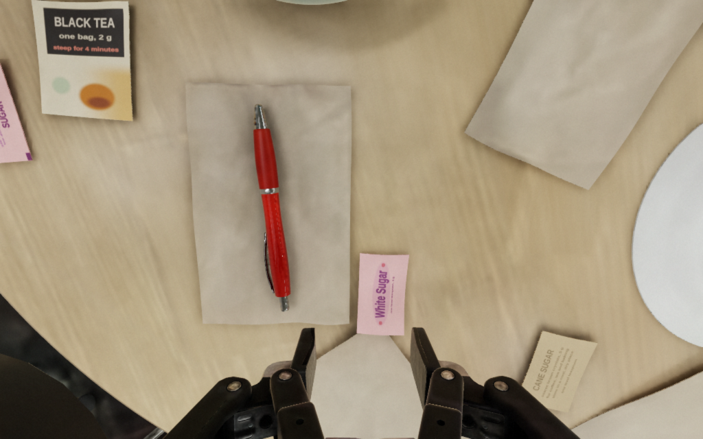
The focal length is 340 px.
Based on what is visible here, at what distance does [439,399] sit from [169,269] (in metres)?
0.20

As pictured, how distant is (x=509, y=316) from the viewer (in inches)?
9.83

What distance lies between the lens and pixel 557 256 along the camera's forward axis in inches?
9.48

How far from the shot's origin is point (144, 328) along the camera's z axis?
0.25m

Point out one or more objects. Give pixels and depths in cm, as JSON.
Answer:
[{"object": "small tan packet", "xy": [549, 366], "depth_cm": 25.2}, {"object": "red pen", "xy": [277, 285], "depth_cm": 22.5}]

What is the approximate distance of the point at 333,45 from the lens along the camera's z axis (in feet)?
0.69

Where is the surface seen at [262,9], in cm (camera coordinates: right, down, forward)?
(-5.5, -12.9, 20.6)

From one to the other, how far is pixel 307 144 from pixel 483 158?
11.9cm

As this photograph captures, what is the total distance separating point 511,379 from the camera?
0.13 meters

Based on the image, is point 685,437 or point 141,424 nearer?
point 685,437

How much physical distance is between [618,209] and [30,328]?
1.45m

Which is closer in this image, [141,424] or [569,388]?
[569,388]

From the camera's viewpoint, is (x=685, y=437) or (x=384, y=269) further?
(x=685, y=437)

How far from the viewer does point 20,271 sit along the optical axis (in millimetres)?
237

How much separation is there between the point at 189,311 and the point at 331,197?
0.442 ft

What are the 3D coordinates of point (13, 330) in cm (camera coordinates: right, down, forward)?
(-103.0, 33.8, 102.1)

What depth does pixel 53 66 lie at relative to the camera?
0.679 feet

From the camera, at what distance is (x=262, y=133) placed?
206 mm
